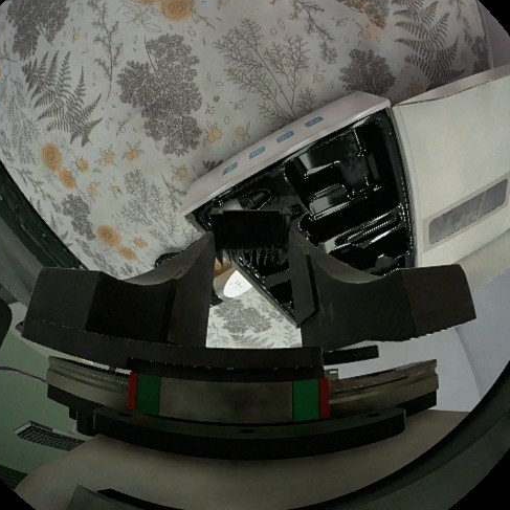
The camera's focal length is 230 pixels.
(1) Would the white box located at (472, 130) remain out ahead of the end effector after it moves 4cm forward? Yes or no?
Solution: Yes
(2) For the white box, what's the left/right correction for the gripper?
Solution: Probably 21.7cm to the right.
